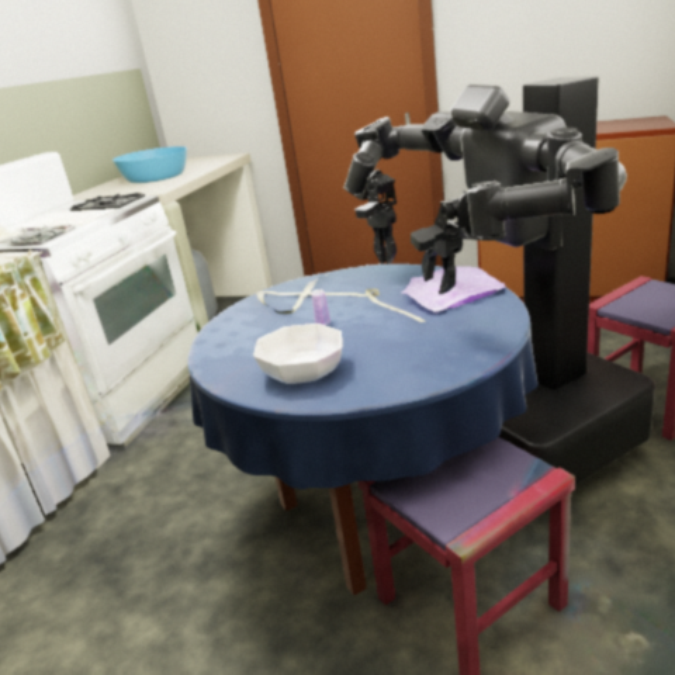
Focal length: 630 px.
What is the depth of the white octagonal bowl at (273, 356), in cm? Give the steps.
Actual size ≈ 21.8 cm
Edges: (254, 358), (341, 349)
Apparent size = √((341 - 254)² + (358 - 349)²) = 87 px
Depth = focal length × actual size / apparent size = 630 × 21.8 / 87 = 157.9 cm
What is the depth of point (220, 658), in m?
1.76
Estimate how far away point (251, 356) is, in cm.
177.2
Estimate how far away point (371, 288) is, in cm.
211.1
